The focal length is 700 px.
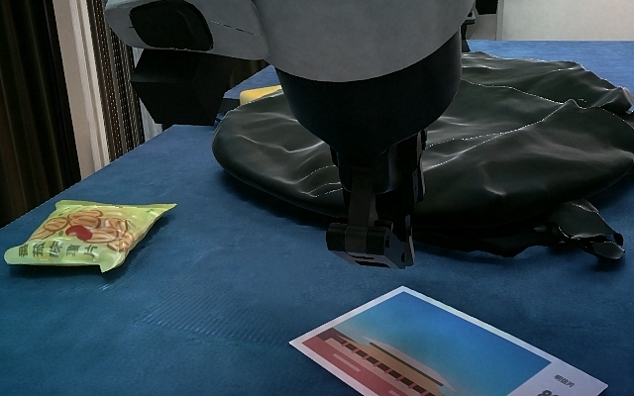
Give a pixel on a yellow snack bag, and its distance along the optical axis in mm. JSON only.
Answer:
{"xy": [113, 225], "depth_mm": 503}

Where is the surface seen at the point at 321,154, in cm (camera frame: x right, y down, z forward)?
(0.4, -3.5, 56.8)

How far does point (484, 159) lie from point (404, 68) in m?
0.285

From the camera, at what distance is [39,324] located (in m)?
0.420

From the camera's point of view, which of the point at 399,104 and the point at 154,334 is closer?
the point at 399,104

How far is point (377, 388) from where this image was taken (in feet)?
1.138

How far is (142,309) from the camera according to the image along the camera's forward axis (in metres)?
0.432

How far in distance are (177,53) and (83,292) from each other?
0.808 feet

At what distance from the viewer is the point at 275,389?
1.156 feet

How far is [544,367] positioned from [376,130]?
0.171m

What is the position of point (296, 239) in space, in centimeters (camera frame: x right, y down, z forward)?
(-1.5, 3.0, 51.8)

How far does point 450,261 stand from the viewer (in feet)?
1.555

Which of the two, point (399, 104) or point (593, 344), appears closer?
point (399, 104)

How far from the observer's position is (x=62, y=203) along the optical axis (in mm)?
564

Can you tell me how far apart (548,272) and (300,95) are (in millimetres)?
261

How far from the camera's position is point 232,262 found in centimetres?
48.6

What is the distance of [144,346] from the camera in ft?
1.292

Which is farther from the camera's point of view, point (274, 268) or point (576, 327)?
point (274, 268)
